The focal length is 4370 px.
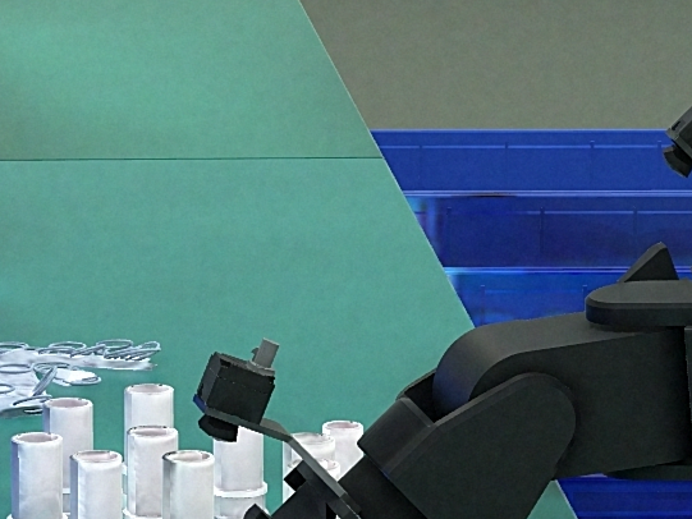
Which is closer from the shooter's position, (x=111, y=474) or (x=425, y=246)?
(x=111, y=474)

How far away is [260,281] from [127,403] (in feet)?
2.001

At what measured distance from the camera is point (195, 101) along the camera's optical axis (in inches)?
141.57

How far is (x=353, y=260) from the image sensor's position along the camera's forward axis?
115.45 inches

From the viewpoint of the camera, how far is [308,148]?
132.70 inches

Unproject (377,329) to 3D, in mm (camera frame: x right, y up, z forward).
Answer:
(20, -43, 2713)

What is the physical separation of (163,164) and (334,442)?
116.5cm

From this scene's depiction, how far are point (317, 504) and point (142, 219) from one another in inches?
49.31

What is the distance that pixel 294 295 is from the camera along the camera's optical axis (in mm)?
2813

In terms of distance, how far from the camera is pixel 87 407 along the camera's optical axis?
2.218m

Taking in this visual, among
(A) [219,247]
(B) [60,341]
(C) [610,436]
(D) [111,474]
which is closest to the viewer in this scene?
(C) [610,436]

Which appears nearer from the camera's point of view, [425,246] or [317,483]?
[317,483]

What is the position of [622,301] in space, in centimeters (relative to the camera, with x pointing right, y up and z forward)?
(11.6, -1.8, 184.4)

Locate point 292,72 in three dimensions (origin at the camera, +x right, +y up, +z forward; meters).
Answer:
(-0.046, 0.161, 3.758)

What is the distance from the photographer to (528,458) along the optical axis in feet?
5.976

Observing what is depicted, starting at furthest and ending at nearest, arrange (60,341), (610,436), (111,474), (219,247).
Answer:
(219,247) > (60,341) > (111,474) > (610,436)

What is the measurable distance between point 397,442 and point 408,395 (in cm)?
5.1

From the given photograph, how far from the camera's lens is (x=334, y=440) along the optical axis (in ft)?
7.058

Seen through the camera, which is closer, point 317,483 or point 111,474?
point 317,483

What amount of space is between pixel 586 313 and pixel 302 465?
140 mm

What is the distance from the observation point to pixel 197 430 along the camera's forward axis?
2442 mm

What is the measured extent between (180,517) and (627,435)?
0.337 metres

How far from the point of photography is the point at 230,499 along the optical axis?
2.213 m
